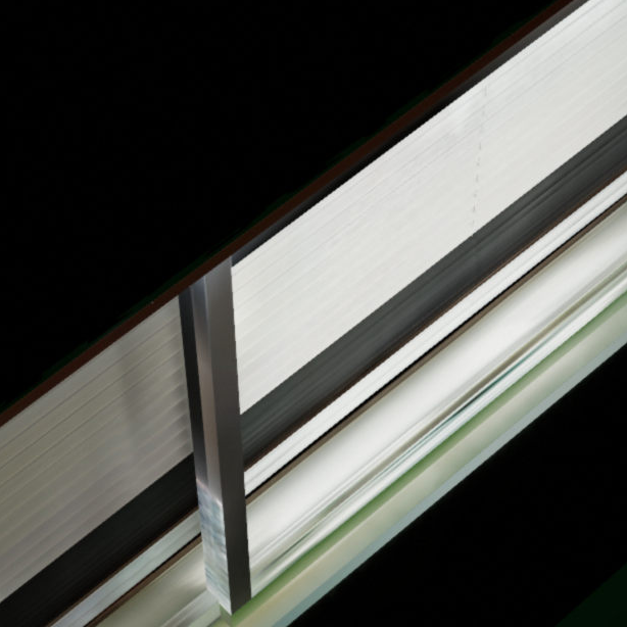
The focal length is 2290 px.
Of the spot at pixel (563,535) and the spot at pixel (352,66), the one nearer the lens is the spot at pixel (352,66).
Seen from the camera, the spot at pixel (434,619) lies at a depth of 3.78 metres.
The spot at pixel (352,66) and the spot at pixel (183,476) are 0.77 metres apart.
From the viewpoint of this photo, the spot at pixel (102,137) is 2.11 metres away.
